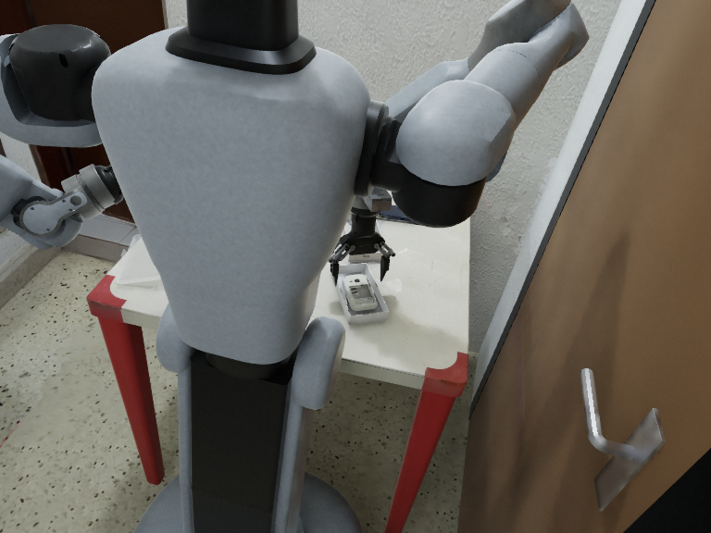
Is distance camera to the white phone located at (363, 301) smaller than 60 cm?
(1) Yes
(2) No
2
I'm trying to tell which is farther from the camera, the point at (367, 148) or the point at (233, 112).
(1) the point at (233, 112)
(2) the point at (367, 148)
2
Which one is closer to the lens, the point at (625, 317) or the point at (345, 154), in this image?
(1) the point at (345, 154)
(2) the point at (625, 317)
1
